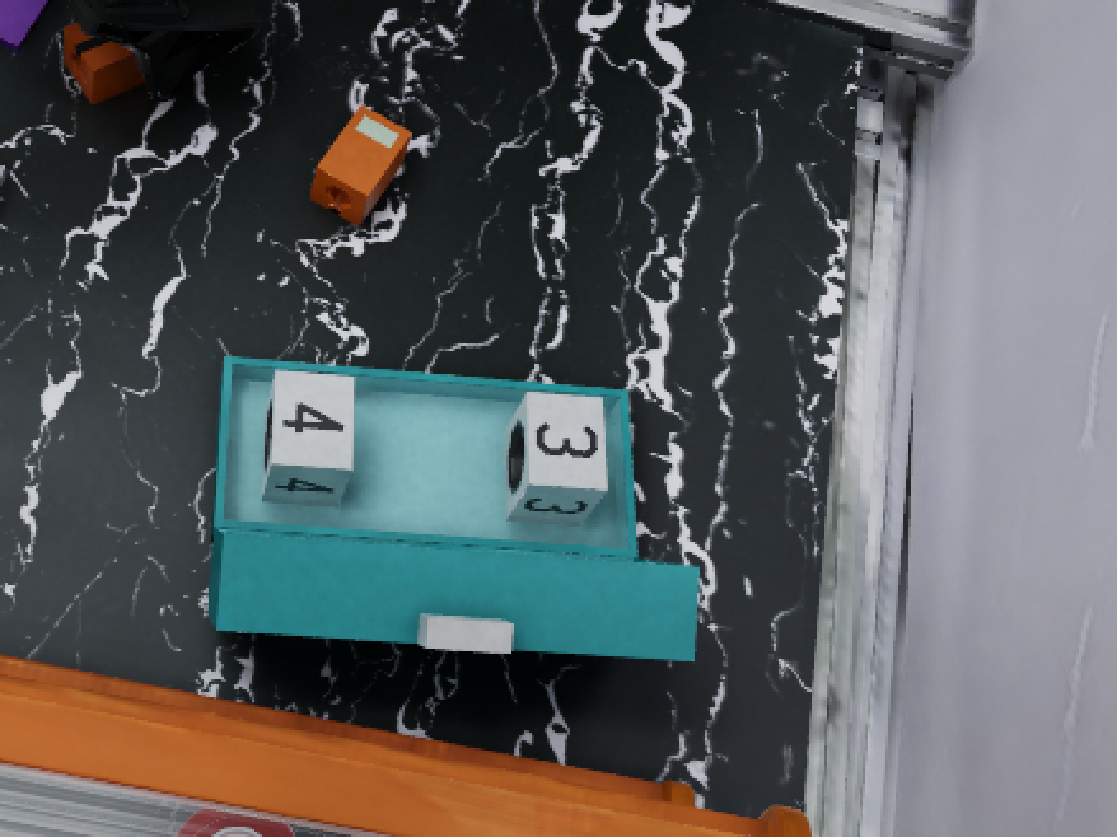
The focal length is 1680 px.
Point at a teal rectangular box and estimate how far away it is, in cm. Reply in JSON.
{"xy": [428, 566], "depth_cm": 67.5}
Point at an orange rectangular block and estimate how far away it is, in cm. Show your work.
Pixel: (365, 159)
Endpoints: (328, 210), (398, 109)
Size in pixels = sqrt((398 - 328)^2 + (210 - 109)^2) = 123 px
Physical size ≈ 6.5 cm
Distance = focal length * physical size / size in pixels = 1680 * 6.5 / 123 = 88.8 cm
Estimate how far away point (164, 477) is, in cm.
78.2
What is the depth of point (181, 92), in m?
0.878
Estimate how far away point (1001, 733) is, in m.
0.735
